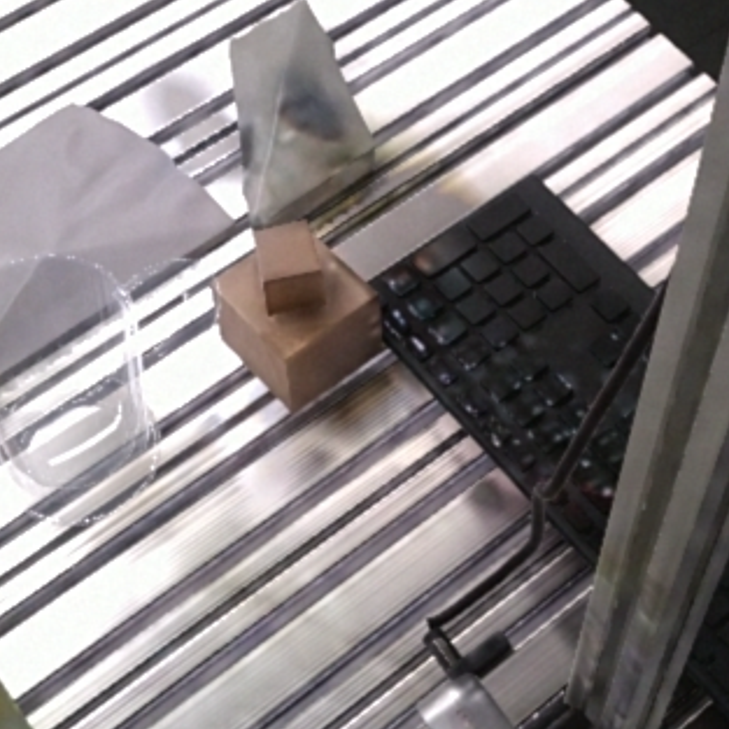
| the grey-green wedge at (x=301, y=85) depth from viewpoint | 40 inches |
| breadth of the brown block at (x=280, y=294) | 3 inches |
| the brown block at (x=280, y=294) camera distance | 35 inches |
